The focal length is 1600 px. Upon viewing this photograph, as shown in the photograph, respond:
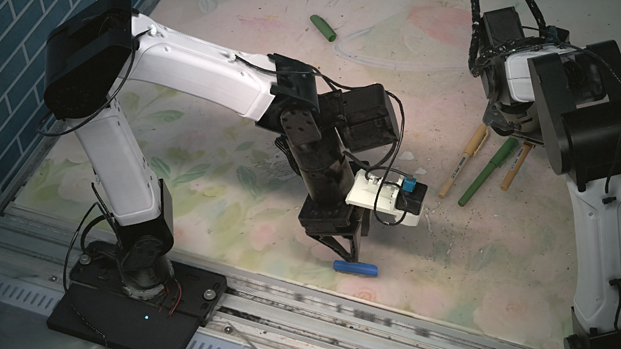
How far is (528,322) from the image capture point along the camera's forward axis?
1963 mm

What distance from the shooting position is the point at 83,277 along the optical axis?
2.061 meters

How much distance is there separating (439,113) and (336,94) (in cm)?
38.4

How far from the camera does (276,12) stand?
7.918 feet

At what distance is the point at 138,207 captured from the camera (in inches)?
75.21

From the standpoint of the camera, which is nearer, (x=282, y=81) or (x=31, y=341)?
(x=282, y=81)

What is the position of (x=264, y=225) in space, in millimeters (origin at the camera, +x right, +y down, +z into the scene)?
(-61, 68, 2118)

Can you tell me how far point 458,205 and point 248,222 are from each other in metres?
0.278

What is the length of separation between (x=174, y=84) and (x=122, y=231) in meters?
0.238

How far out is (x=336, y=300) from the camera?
2.030m

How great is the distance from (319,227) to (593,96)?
0.408 metres

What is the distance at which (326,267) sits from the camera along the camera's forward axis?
205.8 cm

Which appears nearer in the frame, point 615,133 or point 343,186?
point 615,133

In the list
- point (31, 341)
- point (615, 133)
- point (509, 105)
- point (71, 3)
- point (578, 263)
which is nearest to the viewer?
point (615, 133)

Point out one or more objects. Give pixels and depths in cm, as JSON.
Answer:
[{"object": "green pen", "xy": [467, 194], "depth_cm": 210.3}, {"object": "blue pen cap", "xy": [372, 269], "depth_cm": 203.0}, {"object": "dark orange pen", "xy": [513, 170], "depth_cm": 205.6}, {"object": "tan pen cap", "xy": [483, 132], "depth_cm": 217.6}]

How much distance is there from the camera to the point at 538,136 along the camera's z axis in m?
2.013

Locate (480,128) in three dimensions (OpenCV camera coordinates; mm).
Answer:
(231, -62, 2178)

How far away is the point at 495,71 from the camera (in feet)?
6.093
